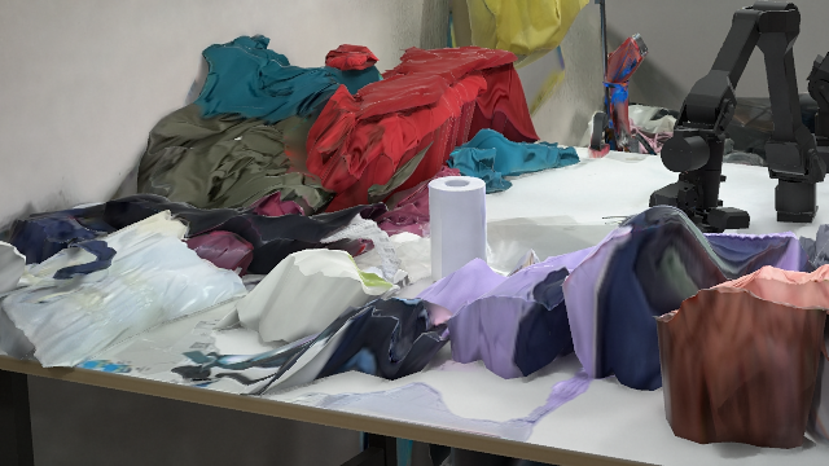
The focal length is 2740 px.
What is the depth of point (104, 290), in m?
4.299
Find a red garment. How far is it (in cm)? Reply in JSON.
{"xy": [417, 79], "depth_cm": 503.4}
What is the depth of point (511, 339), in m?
3.989
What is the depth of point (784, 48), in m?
4.568
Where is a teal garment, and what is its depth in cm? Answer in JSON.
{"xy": [499, 152], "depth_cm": 506.6}
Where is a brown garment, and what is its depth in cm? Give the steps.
Location: (759, 355)
Edge pixels: (718, 442), (745, 288)
Size in the image = sqrt((745 - 718)^2 + (442 - 288)^2) = 156 px
True size: about 21.1 cm
Distance from the camera = focal length * true size / size in the image = 2740 * 21.1 / 156 = 370.6 cm
